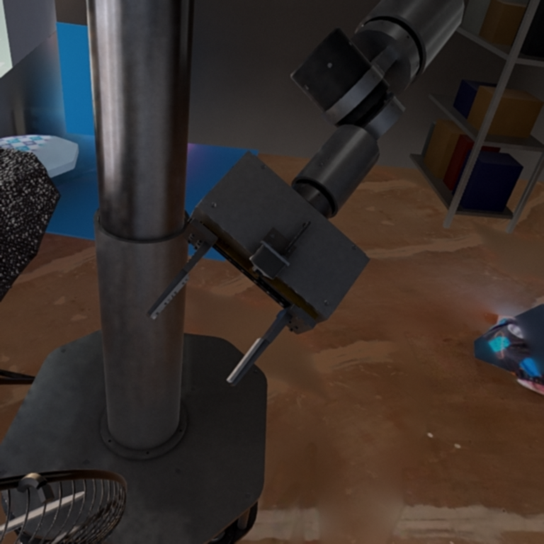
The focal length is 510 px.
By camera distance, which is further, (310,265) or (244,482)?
(244,482)

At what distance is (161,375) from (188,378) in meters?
0.319

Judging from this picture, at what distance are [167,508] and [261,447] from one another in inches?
9.78

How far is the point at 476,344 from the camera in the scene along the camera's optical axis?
2.116 metres

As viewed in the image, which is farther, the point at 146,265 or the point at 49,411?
the point at 49,411

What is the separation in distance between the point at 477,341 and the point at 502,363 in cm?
13.8

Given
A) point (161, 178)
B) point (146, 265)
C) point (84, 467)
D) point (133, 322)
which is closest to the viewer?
point (161, 178)

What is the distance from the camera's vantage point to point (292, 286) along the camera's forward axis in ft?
1.408

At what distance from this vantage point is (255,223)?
432mm

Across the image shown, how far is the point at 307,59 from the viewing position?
0.483 m

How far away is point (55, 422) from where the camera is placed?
45.62 inches

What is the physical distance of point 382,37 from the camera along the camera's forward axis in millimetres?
515

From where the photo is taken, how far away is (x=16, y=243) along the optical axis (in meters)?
1.074

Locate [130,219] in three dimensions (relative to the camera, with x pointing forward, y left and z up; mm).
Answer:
(793, 219, 82)

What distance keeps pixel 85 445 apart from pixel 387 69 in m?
0.992

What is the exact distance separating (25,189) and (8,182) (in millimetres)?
44

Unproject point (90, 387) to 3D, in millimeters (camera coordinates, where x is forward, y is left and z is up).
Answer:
(1252, 444, -281)

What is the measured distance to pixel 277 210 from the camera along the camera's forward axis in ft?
1.451

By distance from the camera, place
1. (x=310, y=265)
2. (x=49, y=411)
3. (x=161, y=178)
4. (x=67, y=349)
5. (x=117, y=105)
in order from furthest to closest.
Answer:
(x=67, y=349)
(x=49, y=411)
(x=161, y=178)
(x=117, y=105)
(x=310, y=265)

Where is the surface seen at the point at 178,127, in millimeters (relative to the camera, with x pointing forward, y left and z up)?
(743, 135, 210)

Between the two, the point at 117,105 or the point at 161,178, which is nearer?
the point at 117,105

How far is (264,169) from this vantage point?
448 millimetres

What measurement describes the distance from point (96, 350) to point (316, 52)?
108.6 centimetres
